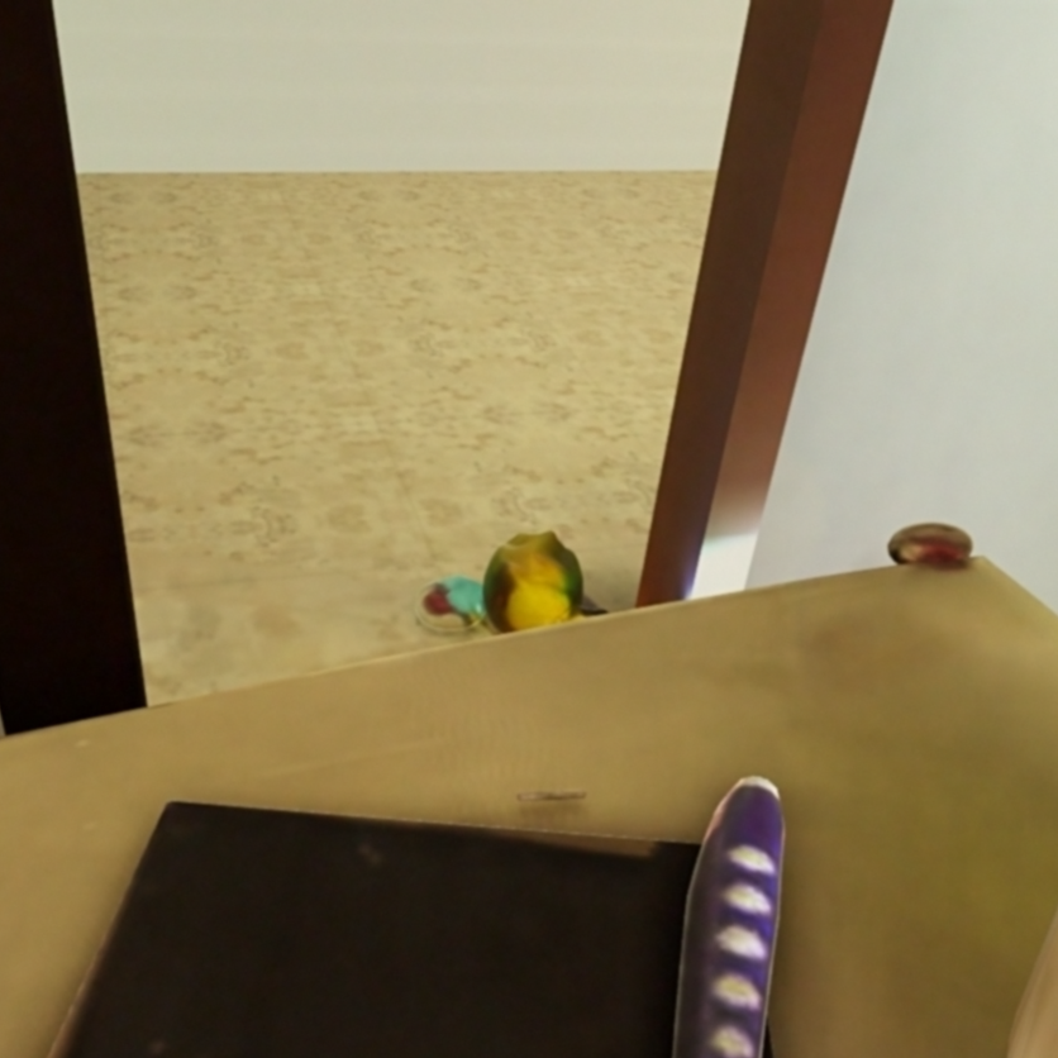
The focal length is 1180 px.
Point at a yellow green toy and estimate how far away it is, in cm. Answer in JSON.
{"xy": [514, 596], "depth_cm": 149.7}
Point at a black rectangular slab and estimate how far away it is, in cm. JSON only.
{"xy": [509, 933], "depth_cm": 22.5}
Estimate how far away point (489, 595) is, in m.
1.532
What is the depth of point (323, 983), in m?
0.213
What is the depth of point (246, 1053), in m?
0.201
